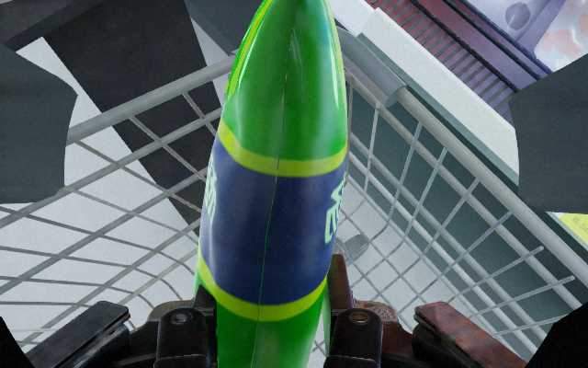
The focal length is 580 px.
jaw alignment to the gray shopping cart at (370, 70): right by 52 mm and up by 43 mm
